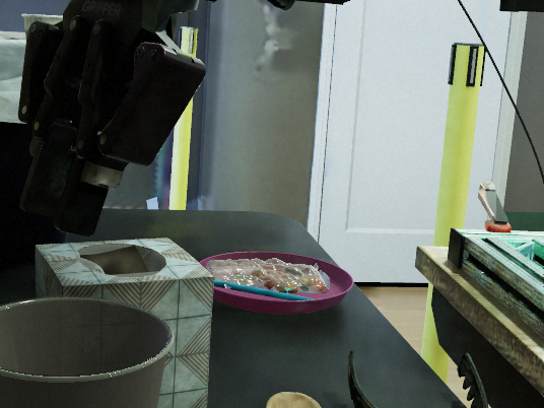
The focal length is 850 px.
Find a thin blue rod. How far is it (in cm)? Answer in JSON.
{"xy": [271, 294], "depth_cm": 94.4}
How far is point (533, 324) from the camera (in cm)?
76.6
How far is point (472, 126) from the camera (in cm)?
183.4
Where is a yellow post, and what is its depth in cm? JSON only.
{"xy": [455, 134], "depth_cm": 183.6}
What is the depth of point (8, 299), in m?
0.925
